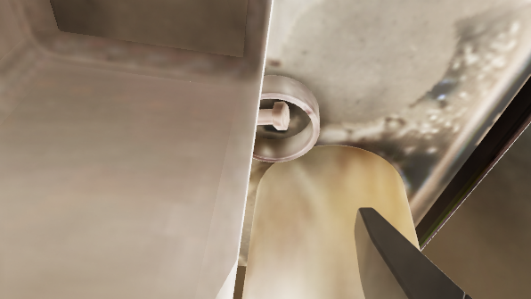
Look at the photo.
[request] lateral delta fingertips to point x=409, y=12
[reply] Just about 4.6 cm to the right.
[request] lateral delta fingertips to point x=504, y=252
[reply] Just about 25.5 cm to the right.
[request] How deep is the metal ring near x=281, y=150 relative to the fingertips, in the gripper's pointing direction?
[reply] Roughly 5.0 cm ahead of the tips.
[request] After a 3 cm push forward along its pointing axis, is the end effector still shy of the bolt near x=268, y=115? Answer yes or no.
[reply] Yes.
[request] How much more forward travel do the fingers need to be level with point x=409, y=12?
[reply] Around 4.9 cm forward.
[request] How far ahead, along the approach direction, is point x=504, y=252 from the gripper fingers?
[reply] 18.8 cm more.
